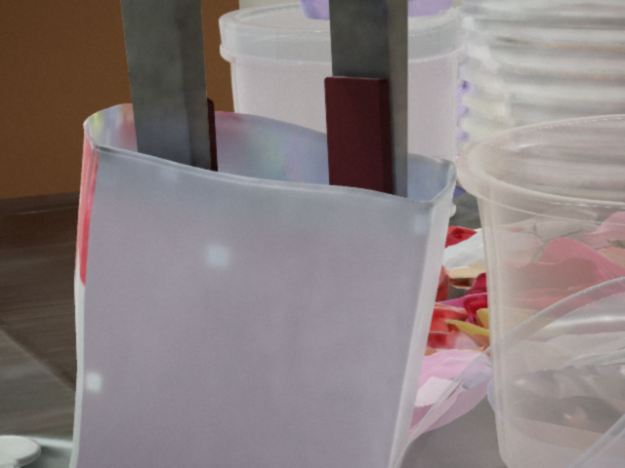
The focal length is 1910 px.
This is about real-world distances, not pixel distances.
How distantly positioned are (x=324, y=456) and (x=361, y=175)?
77 millimetres

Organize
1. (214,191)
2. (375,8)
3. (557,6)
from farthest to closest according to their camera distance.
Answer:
(557,6) > (375,8) > (214,191)

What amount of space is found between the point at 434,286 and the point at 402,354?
0.046m

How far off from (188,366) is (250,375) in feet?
0.046

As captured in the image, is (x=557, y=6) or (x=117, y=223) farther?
(x=557, y=6)

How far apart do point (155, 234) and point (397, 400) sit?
6.5cm

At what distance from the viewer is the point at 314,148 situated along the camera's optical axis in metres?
0.497

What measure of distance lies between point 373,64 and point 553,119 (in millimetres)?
299

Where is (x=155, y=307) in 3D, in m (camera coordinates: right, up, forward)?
(-0.035, -0.016, 0.421)

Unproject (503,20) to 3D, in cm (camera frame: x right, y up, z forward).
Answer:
(7.7, 8.6, 76.9)

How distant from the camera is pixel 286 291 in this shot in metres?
0.414

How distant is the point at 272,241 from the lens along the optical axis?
410mm

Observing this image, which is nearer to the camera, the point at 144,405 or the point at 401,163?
the point at 144,405

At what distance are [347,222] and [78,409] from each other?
0.077 meters

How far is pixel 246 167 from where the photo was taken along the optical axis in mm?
500

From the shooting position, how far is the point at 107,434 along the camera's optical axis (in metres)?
0.431

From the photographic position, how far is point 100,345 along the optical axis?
42.7 centimetres

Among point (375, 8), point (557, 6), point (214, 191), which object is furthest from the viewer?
point (557, 6)

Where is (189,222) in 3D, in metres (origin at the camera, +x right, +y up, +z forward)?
(-0.026, 0.002, 0.413)

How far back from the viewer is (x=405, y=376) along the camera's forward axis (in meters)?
0.427

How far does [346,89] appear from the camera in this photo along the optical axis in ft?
1.536

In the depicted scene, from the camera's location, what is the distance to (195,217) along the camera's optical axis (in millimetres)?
413

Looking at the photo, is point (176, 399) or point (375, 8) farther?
point (375, 8)
